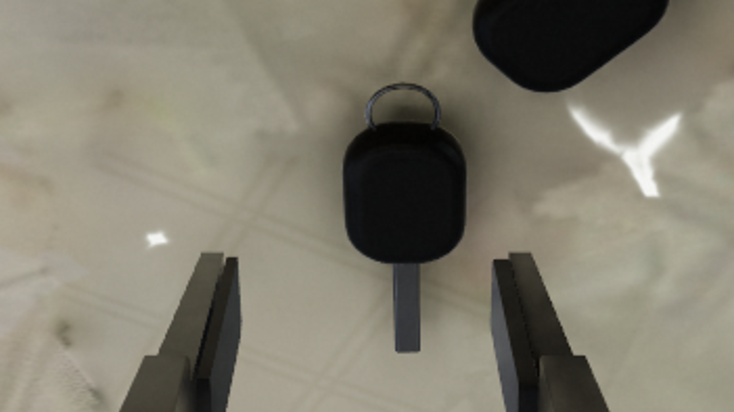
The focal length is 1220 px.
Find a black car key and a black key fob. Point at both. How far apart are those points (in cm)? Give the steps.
Black car key: at (571, 34), depth ≈ 22.7 cm
Black key fob: at (417, 164), depth ≈ 24.6 cm
Difference across the image ≈ 3.7 cm
Depth difference = 24.6 − 22.7 = 1.9 cm
Straight-line distance = √(difference across the image² + depth difference²) = √(3.7² + 1.9²) = 4.2 cm
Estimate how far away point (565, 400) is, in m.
0.17
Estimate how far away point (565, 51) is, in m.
0.23
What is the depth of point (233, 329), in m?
0.21
